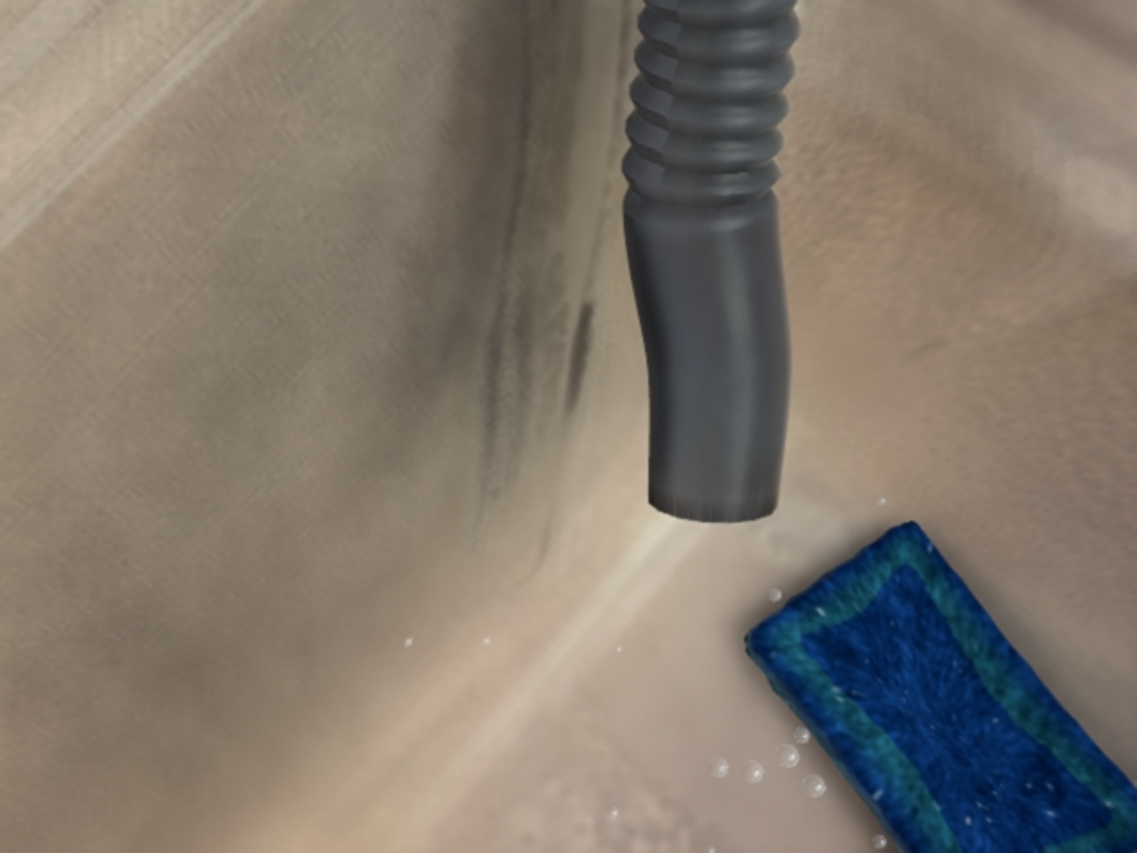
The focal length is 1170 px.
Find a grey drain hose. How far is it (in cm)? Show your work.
Position in the image: (713, 182)
Endpoints: (627, 257), (783, 262)
Size in pixels = sqrt((783 - 627)**2 + (262 - 257)**2) = 156 px
True size ~ 2.5 cm
Distance = focal length * true size / size in pixels = 1170 * 2.5 / 156 = 18.8 cm
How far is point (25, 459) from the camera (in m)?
0.172
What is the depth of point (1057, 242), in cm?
24.2
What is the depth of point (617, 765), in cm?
36.8
